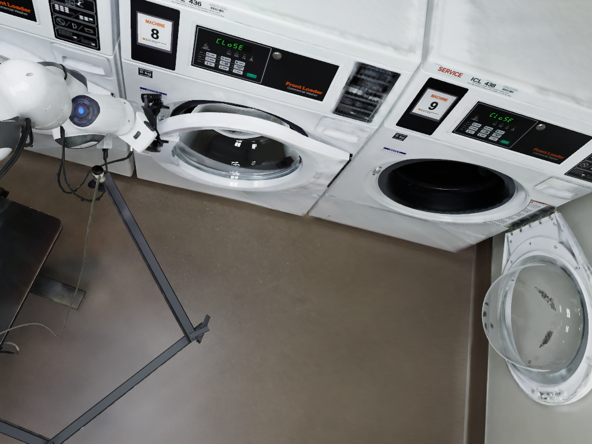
Which has the larger distance to the camera, the spot at (417,440) or the detergent dispenser drawer at (80,62)? -> the spot at (417,440)
What's the distance to the spot at (429,399) from the camera position in feet? -> 7 feet
Can you tell how far the washer door at (523,325) is from the camera in feet? -> 6 feet
need distance the detergent dispenser drawer at (80,62) to the washer door at (523,325)
Answer in feet. -> 5 feet
Give me the depth of the spot at (111,430). Answer in feet. -> 6 feet
Judging from the image, how far is the spot at (429,399) from the spot at (111,430) in feet? -> 4 feet
